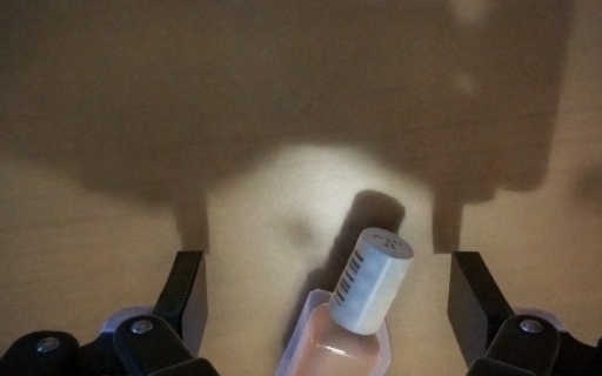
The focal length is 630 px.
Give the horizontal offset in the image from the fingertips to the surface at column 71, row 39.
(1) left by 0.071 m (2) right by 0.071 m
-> (1) left by 0.071 m
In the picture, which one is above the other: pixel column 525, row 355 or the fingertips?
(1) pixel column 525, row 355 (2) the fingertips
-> (2) the fingertips
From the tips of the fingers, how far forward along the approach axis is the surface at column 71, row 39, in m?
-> 0.008 m
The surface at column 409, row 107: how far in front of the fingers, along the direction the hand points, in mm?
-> 9 mm
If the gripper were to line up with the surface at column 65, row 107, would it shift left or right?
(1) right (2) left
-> (2) left
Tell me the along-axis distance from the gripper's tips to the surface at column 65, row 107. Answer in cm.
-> 0.9 cm
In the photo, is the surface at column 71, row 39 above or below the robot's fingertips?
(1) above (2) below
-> (1) above
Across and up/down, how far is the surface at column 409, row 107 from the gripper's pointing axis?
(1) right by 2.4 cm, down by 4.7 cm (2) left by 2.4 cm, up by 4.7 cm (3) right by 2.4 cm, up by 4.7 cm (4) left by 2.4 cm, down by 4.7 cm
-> (3) right by 2.4 cm, up by 4.7 cm
